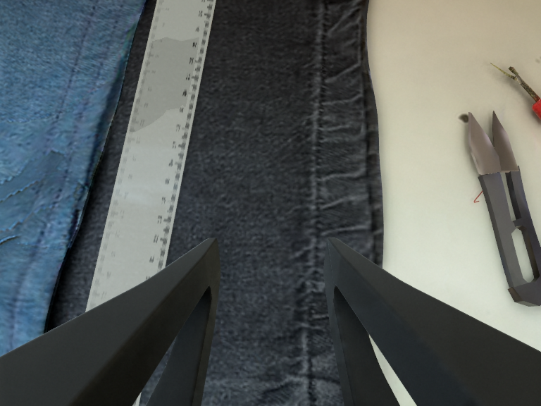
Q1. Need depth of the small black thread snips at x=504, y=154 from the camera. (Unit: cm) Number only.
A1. 16.0

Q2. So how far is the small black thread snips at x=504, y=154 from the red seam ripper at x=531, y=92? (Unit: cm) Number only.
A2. 4.0

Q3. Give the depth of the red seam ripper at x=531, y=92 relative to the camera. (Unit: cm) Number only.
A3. 16.3

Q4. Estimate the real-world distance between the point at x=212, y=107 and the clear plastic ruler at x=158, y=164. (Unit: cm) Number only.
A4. 4.3

